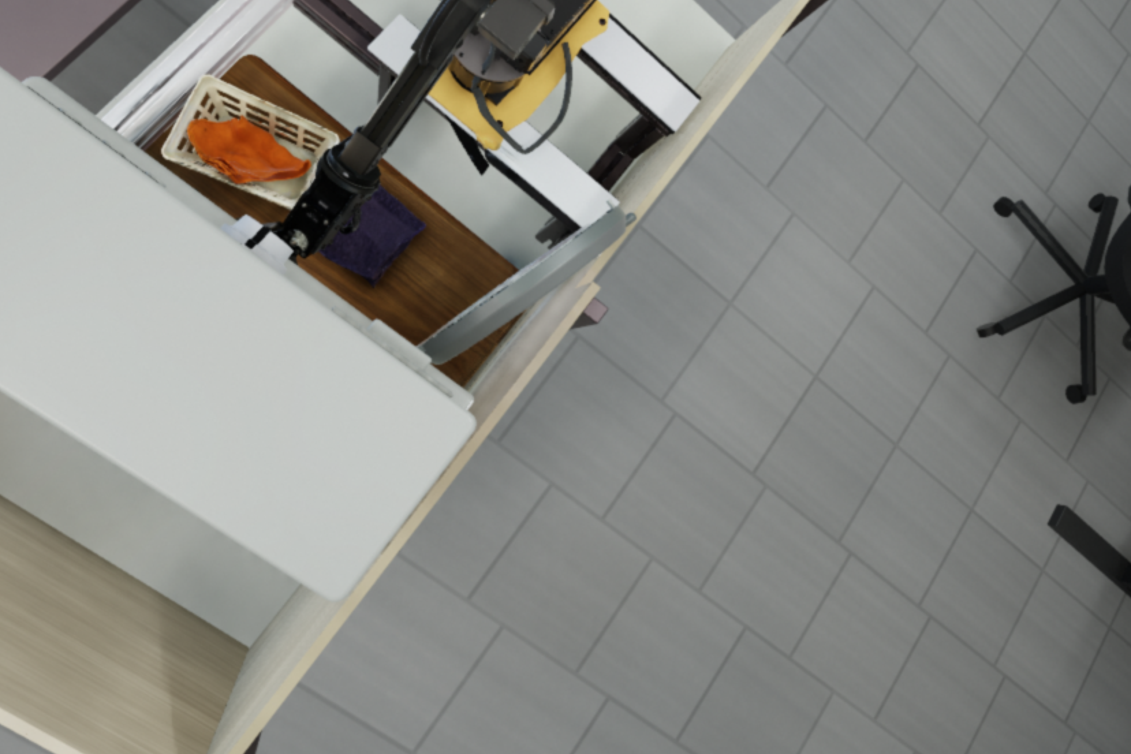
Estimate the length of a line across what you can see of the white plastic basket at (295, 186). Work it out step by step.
True size ~ 10.1 cm
Edge pixels: (231, 185), (269, 102)
Size in pixels = sqrt((269 - 231)**2 + (185 - 102)**2) = 91 px
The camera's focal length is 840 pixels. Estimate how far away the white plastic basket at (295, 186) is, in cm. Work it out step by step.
Distance from the camera = focal length * true size / size in pixels = 840 * 10.1 / 91 = 93.2 cm
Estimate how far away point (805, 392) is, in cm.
217.4
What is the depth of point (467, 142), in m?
0.967
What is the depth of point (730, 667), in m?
2.036
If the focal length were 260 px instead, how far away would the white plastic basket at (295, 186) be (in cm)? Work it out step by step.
Distance from the camera = focal length * true size / size in pixels = 260 * 10.1 / 91 = 28.9 cm
